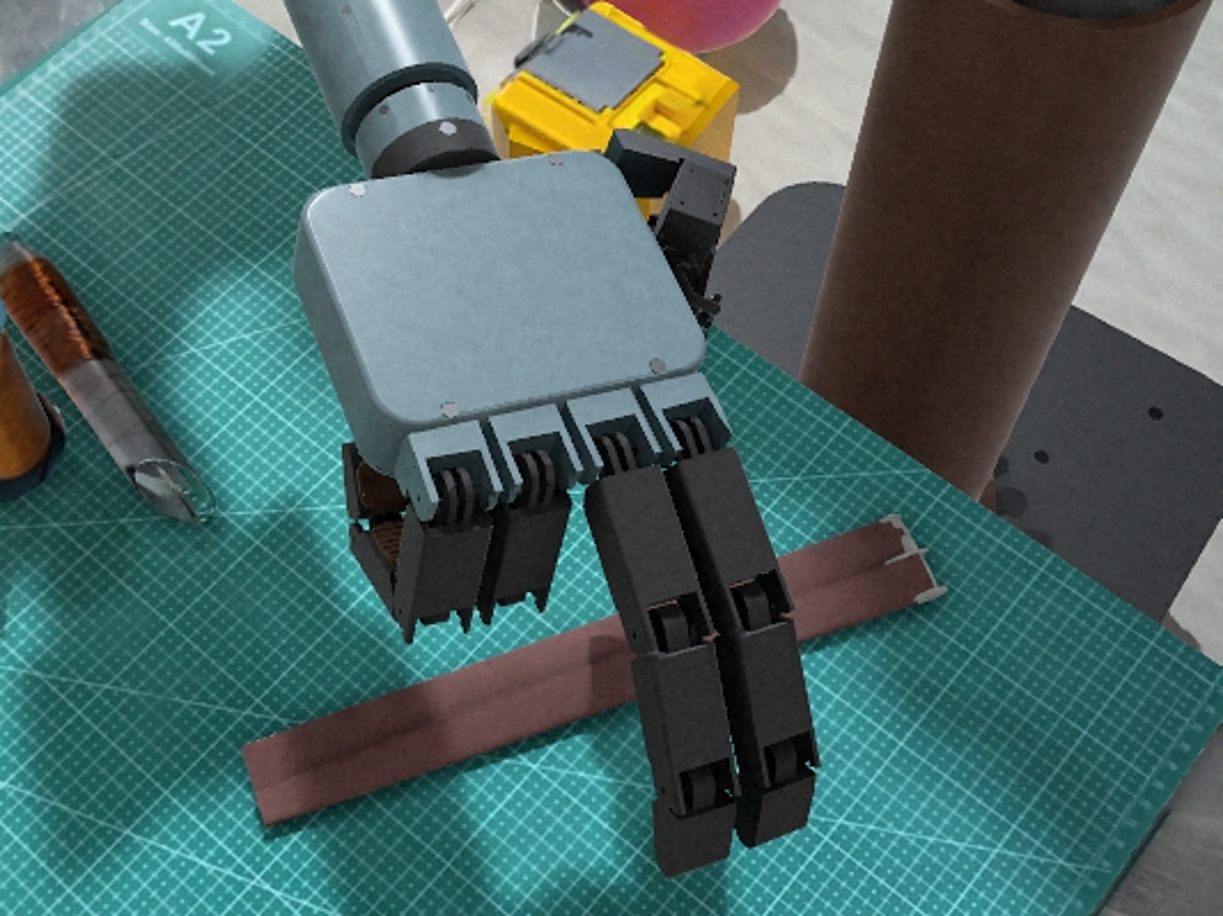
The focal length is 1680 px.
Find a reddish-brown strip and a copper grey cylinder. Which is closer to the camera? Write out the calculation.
Reddish-brown strip: at (317, 767), depth ~ 63.0 cm
Copper grey cylinder: at (67, 336), depth ~ 71.0 cm
Depths: 63.0 < 71.0
Closer to the camera: reddish-brown strip
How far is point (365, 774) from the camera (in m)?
0.629
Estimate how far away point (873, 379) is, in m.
1.104
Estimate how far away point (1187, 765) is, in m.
0.632
